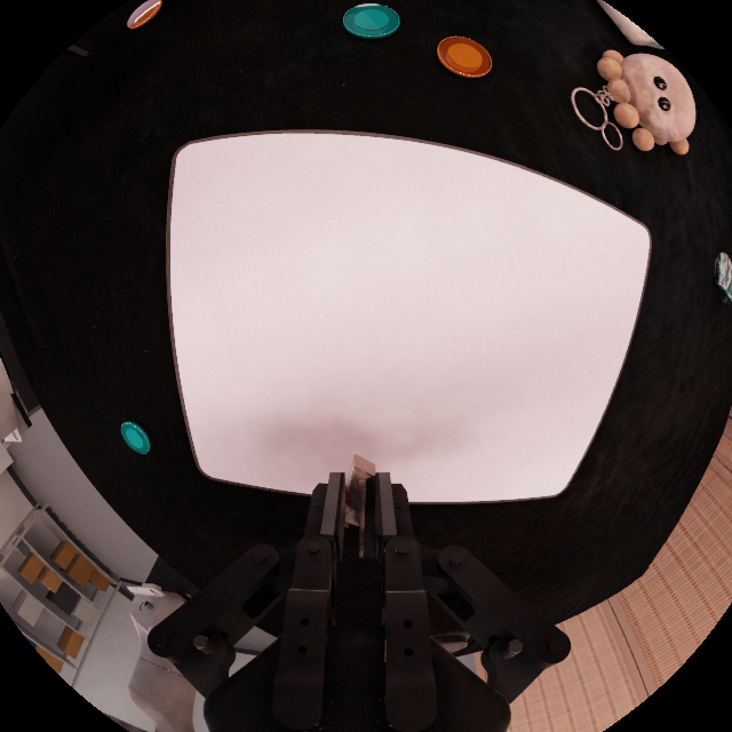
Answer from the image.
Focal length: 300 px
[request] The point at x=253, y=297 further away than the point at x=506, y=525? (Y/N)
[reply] N
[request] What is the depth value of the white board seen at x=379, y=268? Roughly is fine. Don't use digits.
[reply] fourteen centimetres
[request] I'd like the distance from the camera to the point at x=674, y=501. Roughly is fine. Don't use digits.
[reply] twenty-six centimetres
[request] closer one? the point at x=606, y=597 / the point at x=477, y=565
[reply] the point at x=477, y=565
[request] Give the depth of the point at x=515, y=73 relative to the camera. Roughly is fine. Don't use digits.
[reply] ten centimetres
